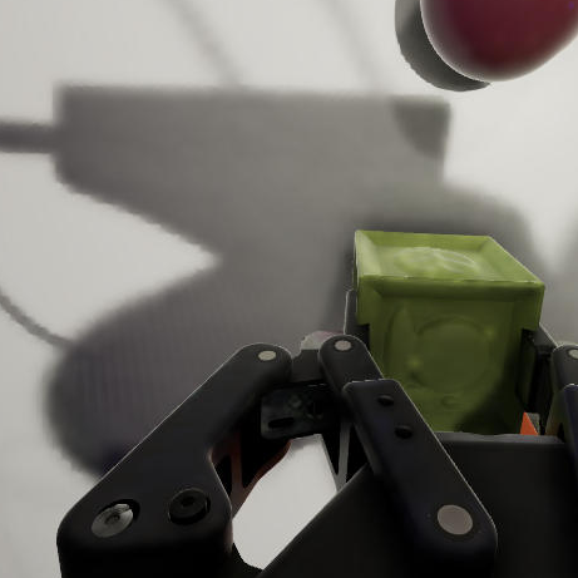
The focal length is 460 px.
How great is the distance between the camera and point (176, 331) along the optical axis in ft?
0.729

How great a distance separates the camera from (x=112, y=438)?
0.250 m

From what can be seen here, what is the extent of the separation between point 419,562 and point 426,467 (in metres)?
0.014

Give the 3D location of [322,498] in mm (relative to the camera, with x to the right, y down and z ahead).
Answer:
(19, 103, 247)

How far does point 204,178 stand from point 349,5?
8.8cm

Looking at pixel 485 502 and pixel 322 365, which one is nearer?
pixel 485 502

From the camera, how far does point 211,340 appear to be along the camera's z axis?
221 mm

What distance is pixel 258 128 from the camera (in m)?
0.182

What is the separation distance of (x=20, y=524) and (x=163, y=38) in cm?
25.0

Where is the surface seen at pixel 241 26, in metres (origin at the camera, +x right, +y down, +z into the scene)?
(-0.017, -0.098, 0.168)

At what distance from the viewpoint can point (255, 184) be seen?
0.191m

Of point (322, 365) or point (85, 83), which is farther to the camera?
point (85, 83)

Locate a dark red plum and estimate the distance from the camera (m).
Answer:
(478, 0), 0.114 m

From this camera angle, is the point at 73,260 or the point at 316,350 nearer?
the point at 316,350

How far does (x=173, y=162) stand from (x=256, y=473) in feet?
0.419

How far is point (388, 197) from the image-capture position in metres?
0.184

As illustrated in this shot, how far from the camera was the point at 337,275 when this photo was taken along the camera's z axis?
20.0cm

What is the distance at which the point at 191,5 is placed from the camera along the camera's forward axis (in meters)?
0.168
